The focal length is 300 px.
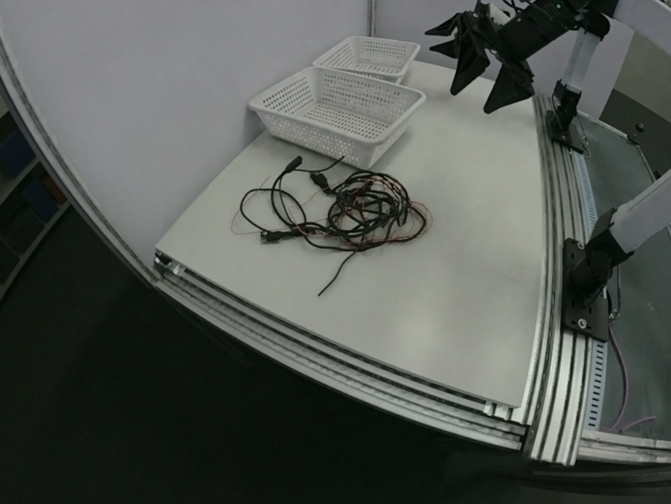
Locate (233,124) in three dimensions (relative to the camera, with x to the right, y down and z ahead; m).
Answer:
(-0.237, -0.289, 0.630)

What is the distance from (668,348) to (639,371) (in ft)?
0.447

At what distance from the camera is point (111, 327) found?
1231 mm

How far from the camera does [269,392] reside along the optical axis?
1.080m

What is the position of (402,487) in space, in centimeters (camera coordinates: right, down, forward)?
(22.8, 85.0, 84.6)

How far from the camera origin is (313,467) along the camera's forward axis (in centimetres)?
91.0

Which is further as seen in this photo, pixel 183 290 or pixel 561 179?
pixel 561 179

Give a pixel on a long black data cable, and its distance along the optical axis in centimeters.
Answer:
(268, 237), 52.7 centimeters

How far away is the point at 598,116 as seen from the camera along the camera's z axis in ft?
2.723

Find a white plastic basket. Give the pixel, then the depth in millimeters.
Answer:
(413, 103), 660 millimeters

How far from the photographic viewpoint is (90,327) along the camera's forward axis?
1.229 m

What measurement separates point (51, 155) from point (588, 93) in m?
1.561

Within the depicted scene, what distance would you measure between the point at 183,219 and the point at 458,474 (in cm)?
120.3

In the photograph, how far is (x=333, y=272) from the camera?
0.494m

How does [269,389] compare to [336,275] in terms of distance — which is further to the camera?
[269,389]

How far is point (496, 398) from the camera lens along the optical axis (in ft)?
1.179

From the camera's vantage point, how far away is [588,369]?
35.6 cm

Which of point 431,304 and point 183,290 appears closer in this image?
point 431,304

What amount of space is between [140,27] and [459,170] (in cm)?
68.6
